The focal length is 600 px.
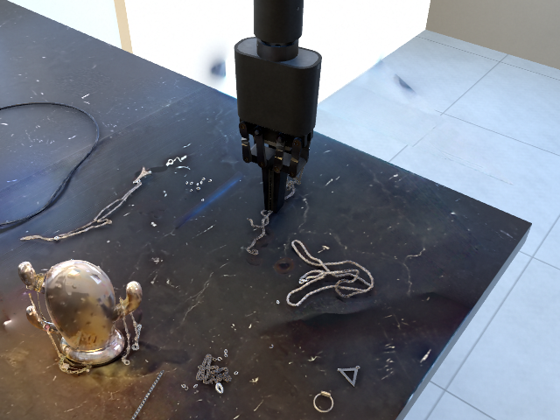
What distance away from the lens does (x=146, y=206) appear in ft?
2.449

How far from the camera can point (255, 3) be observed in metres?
0.566

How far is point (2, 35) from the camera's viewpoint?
111.4cm

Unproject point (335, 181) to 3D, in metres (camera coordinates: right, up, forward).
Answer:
(0.073, 0.037, 0.791)

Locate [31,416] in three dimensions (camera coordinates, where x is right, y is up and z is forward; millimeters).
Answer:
(-218, -181, 528)

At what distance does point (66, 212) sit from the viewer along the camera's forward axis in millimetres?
737

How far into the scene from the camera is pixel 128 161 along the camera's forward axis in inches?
32.24

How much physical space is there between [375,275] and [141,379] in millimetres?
270

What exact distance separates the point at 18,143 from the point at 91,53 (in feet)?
0.925

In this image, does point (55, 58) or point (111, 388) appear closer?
point (111, 388)

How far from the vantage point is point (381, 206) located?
752 mm

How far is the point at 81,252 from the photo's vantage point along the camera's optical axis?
0.684 m

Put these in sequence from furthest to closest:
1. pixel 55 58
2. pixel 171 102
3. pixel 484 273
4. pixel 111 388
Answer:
pixel 55 58, pixel 171 102, pixel 484 273, pixel 111 388

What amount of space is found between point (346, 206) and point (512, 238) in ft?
0.655

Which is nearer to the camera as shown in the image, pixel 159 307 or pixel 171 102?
pixel 159 307

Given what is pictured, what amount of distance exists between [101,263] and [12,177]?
0.217 meters

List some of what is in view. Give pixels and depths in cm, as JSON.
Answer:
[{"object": "silver rope chain", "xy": [319, 277], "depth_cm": 63.9}, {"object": "bunched chain", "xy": [209, 374], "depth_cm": 55.7}, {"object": "silver necklace", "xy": [124, 197], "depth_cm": 75.7}, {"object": "gold necklace", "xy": [46, 327], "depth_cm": 53.9}]

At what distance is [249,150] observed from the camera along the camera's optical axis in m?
0.687
